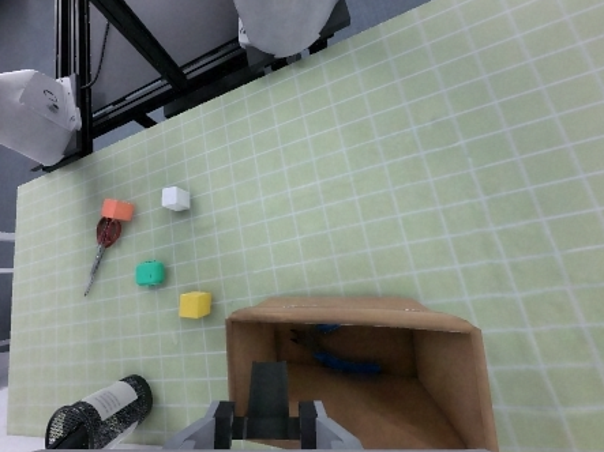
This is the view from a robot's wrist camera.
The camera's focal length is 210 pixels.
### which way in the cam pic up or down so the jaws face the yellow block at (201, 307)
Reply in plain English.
Up, in the image.

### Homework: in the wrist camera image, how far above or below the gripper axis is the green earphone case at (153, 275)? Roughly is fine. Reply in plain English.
About 8 centimetres up.

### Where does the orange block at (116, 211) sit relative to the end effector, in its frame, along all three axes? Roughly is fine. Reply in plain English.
Head 30 centimetres left, 20 centimetres up and 24 centimetres forward.

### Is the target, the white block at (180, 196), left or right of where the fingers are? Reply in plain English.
It's left for the white block at (180, 196).

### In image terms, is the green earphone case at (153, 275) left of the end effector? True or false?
true

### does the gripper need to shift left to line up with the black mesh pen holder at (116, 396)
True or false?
true

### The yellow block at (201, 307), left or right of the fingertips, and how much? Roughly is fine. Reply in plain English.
Something like 11 centimetres left.

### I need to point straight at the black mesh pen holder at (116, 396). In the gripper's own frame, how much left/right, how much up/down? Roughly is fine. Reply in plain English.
The sideways and vertical offset from the gripper's axis to the black mesh pen holder at (116, 396) is 24 centimetres left and 11 centimetres down.

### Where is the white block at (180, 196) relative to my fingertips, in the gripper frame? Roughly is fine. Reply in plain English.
The hand-frame displacement from the fingertips to the white block at (180, 196) is 17 centimetres left, 22 centimetres up and 21 centimetres forward.

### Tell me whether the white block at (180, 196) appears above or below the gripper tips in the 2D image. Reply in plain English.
In the 2D image, the white block at (180, 196) is above the gripper tips.

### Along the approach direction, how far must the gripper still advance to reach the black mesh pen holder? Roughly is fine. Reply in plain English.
21 centimetres more.

